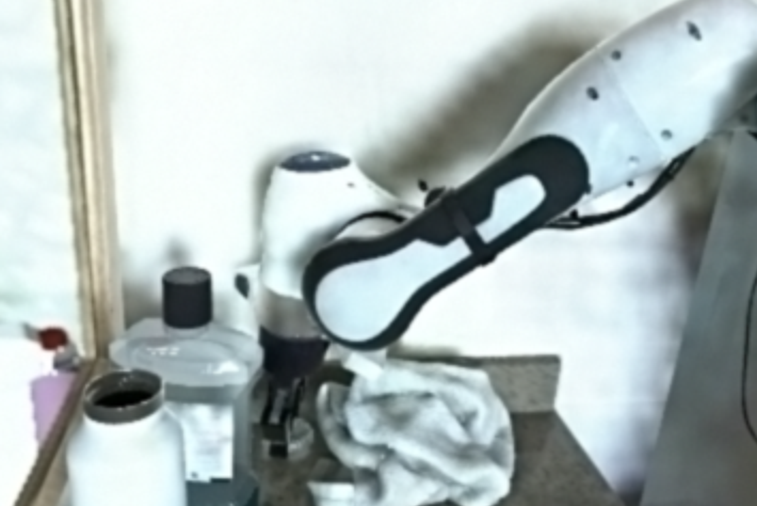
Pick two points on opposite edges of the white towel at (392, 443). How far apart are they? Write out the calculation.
Actual size ~ 22.7 cm
Opposite edges: (322, 436), (513, 456)
Size in the image = sqrt((513 - 322)**2 + (456 - 436)**2) = 192 px
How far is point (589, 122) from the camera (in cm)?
50.3
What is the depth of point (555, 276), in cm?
85.7
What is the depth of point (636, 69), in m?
0.49
